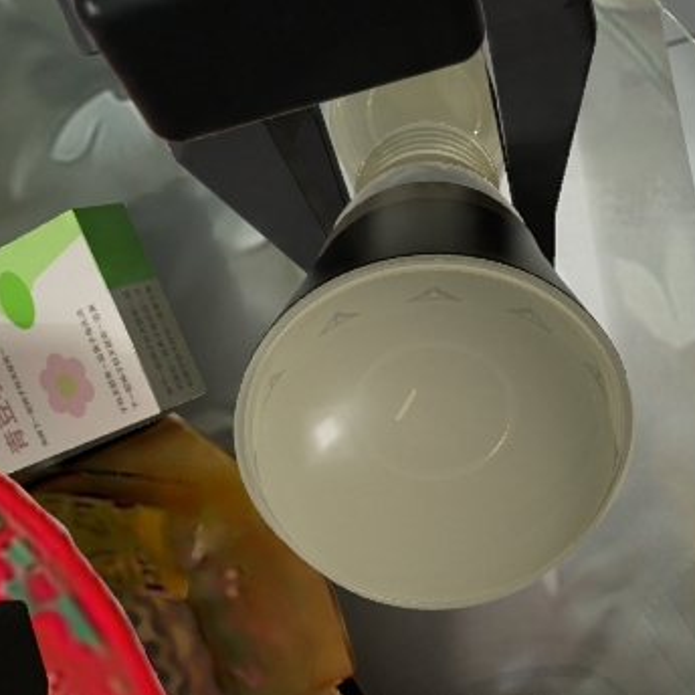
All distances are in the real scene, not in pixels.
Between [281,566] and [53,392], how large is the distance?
0.395 ft

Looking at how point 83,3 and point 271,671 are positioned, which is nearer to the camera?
point 83,3

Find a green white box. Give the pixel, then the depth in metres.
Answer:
(79, 300), 0.414 metres

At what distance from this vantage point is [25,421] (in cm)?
44.3

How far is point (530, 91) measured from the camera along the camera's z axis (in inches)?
7.29

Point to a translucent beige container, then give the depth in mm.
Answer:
[431,443], 124 mm

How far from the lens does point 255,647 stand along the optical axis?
0.43 m

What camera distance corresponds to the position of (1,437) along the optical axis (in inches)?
17.80

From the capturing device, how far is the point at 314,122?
0.24 m

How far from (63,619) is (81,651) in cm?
1.3

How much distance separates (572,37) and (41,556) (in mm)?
258

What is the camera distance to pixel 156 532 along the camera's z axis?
1.448ft

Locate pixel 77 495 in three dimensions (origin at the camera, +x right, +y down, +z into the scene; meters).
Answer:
(-0.119, 0.067, 0.456)

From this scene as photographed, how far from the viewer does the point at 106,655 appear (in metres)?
0.35

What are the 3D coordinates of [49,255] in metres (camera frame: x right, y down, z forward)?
(-0.118, -0.036, 0.416)

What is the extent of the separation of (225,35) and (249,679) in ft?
1.23

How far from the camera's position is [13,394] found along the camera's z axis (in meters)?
0.44
